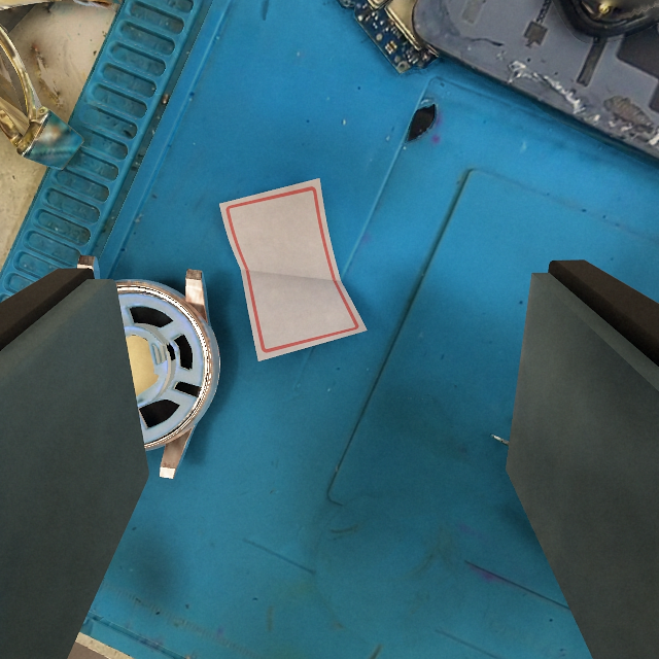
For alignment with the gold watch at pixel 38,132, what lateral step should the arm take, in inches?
2.7 left

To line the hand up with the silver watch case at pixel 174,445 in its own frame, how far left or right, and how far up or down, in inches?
1.5 left, then 2.0 down

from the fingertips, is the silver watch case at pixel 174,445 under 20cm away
Yes

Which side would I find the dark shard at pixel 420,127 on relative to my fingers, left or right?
right

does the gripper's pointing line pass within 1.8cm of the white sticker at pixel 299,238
Yes

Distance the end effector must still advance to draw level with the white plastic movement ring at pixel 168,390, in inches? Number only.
2.4

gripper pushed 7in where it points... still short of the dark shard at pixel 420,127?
No

